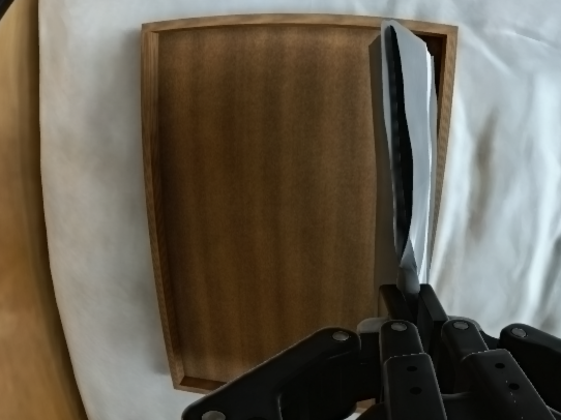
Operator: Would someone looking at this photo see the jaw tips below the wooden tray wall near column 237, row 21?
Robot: Yes.
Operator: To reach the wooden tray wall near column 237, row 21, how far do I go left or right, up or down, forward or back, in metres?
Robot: Left 0.103 m / up 0.158 m / forward 0.158 m.
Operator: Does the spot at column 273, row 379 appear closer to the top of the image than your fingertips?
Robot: No.
